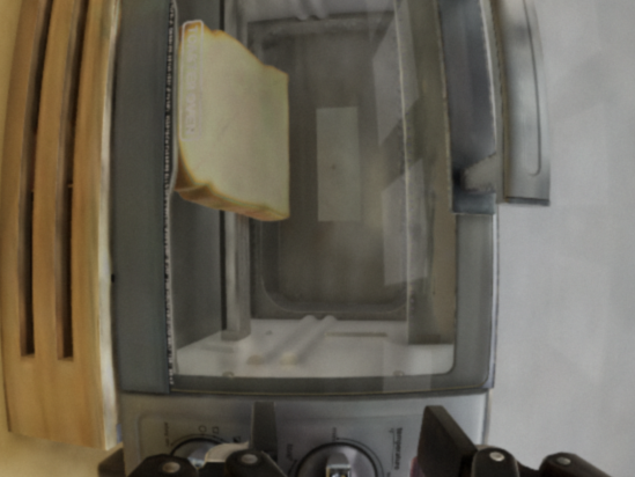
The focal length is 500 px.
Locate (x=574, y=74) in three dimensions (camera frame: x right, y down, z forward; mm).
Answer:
(370, -244, 641)

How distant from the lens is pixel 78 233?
0.214m

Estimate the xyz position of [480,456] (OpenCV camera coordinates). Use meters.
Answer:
(0.043, 0.055, 0.117)

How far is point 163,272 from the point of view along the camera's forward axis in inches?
8.37

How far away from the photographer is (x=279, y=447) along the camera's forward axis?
0.680 ft

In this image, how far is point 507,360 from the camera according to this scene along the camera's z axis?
676 millimetres

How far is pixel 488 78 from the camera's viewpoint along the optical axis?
0.755ft

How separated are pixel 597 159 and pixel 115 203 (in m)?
0.661

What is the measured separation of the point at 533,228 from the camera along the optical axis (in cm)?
66.2

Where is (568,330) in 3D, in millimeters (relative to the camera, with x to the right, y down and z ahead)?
(368, 122, 664)

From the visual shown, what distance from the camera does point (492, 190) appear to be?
0.654 feet

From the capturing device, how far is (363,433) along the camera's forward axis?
0.686ft

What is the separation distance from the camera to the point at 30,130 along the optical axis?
23.0cm

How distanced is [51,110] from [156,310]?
0.115 metres

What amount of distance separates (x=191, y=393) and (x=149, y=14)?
0.181 m
